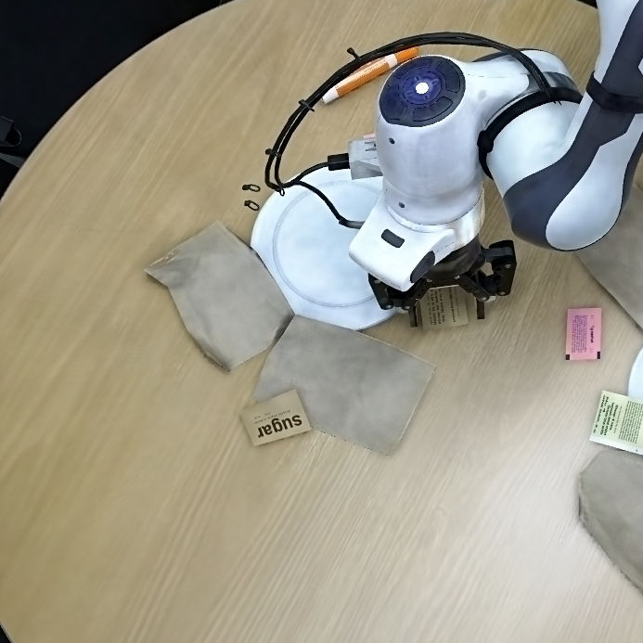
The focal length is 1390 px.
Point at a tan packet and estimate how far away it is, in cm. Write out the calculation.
Location: (289, 410)
Endpoints: (247, 431), (303, 409)
Apparent size = √((303 - 247)² + (431 - 409)²) = 60 px
Actual size ≈ 5.9 cm
Depth = focal length × actual size / apparent size = 1390 × 5.9 / 60 = 136.7 cm
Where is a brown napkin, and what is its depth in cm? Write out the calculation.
Location: (380, 393)
Endpoints: (272, 349), (412, 414)
Apparent size = √((412 - 272)² + (414 - 349)²) = 154 px
Actual size ≈ 15.8 cm
Depth = focal length × actual size / apparent size = 1390 × 15.8 / 154 = 142.6 cm
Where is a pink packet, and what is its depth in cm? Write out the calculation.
Location: (586, 324)
Endpoints: (582, 359), (584, 308)
Apparent size = √((584 - 582)² + (359 - 308)²) = 51 px
Actual size ≈ 5.4 cm
Depth = focal length × actual size / apparent size = 1390 × 5.4 / 51 = 147.2 cm
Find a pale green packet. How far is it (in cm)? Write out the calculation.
Location: (623, 412)
Endpoints: (621, 448), (634, 398)
Apparent size = √((634 - 621)² + (448 - 398)²) = 52 px
Actual size ≈ 5.2 cm
Depth = focal length × actual size / apparent size = 1390 × 5.2 / 52 = 139.0 cm
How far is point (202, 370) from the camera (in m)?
1.411
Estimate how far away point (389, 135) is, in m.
1.112
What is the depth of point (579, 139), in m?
1.054
